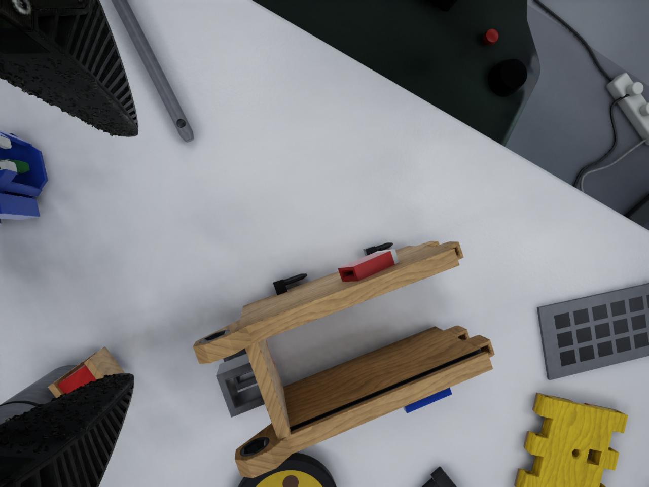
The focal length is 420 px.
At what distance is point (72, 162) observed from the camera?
30.0 centimetres

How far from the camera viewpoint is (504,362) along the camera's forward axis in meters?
0.354

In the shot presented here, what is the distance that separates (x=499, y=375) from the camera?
35.4 centimetres

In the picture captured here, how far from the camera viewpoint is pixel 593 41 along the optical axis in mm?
1227

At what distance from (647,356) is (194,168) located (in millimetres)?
416

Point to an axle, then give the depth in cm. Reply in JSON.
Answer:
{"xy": [131, 20], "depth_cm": 29.2}

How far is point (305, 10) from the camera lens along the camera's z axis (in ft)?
2.587

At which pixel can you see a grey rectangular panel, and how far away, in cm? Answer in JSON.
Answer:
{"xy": [606, 332], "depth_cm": 36.5}

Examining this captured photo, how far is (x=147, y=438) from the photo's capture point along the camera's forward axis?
0.311 meters

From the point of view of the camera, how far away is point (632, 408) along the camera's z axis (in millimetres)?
374

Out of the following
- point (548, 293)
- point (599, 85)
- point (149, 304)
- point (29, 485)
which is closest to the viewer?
point (29, 485)

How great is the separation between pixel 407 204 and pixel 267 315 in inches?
6.03

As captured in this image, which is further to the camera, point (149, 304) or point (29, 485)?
point (149, 304)

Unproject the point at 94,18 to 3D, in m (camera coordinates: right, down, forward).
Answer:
(-0.070, -0.068, 0.129)

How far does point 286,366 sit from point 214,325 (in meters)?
0.063

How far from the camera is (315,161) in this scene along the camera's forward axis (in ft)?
1.072

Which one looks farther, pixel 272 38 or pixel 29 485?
pixel 272 38

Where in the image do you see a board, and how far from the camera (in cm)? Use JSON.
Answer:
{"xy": [579, 422], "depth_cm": 35.2}

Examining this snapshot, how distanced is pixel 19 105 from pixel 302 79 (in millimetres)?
199

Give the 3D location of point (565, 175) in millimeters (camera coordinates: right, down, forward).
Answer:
(693, -196, 1224)

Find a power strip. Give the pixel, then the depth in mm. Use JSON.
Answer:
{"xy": [632, 91], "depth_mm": 1183}
